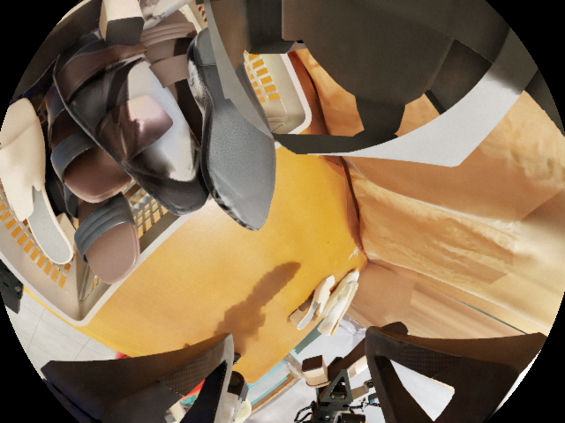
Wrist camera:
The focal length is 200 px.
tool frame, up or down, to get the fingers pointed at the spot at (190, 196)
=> up
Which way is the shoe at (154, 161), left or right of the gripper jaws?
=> left
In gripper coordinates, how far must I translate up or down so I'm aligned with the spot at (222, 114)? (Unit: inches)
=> up by 6.1
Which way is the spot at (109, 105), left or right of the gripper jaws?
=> left
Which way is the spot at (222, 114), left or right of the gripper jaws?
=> left
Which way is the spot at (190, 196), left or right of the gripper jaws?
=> left
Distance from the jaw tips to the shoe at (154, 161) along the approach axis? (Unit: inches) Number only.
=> 3.1
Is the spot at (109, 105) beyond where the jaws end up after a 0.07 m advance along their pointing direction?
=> nope
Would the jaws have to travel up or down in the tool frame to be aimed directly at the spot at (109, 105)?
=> up
